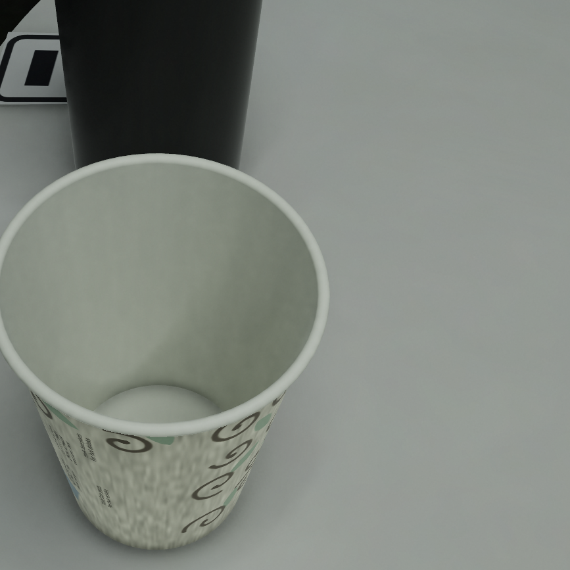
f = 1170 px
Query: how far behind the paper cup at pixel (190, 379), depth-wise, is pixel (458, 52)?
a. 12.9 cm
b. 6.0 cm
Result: a.
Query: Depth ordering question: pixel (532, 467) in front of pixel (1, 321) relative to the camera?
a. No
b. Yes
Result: a.
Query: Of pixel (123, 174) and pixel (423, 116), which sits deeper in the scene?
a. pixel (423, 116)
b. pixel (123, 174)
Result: a.
